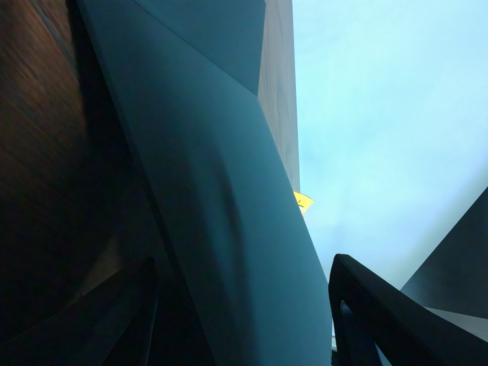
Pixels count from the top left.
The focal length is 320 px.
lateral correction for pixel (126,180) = Left.
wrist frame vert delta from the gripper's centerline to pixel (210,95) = Up 36 millimeters.
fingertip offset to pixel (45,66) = Left 51 millimeters / up 58 millimeters / forward 12 millimeters.
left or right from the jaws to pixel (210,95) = Left.
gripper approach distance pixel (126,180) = 30 millimeters.
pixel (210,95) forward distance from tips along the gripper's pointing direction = 77 millimeters.
